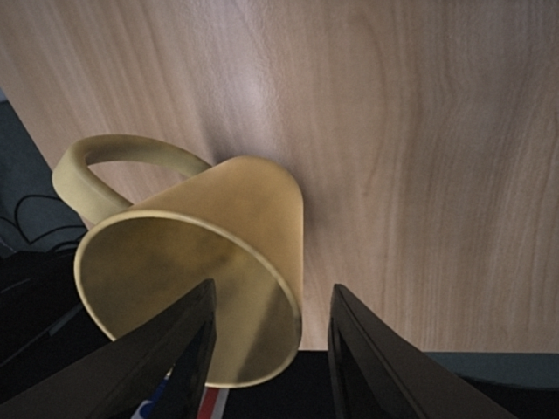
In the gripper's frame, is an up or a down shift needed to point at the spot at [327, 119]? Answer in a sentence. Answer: In the end effector's frame, pointing straight at the spot at [327, 119] requires the gripper to move up.
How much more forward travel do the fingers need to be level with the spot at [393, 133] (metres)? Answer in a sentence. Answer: For the fingertips to be even with the spot at [393, 133], the arm must advance 0.077 metres.
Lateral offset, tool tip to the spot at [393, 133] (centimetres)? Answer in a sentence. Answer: I need to move sideways to line up with the spot at [393, 133], and the move is 6.8 centimetres right.
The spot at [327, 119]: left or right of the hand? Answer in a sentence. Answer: To line up with the spot at [327, 119], the gripper must shift right.
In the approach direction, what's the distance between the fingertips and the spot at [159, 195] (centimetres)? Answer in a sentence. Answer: Along the gripper's pointing direction, the spot at [159, 195] lies ahead of the fingertips by 0.8 centimetres.
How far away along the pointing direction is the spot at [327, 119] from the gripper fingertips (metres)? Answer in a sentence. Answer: The axial distance from the jaws to the spot at [327, 119] is 0.083 metres.
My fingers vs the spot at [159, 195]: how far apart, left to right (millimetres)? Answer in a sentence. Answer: To line the gripper up with the spot at [159, 195], it needs to move 40 millimetres left.
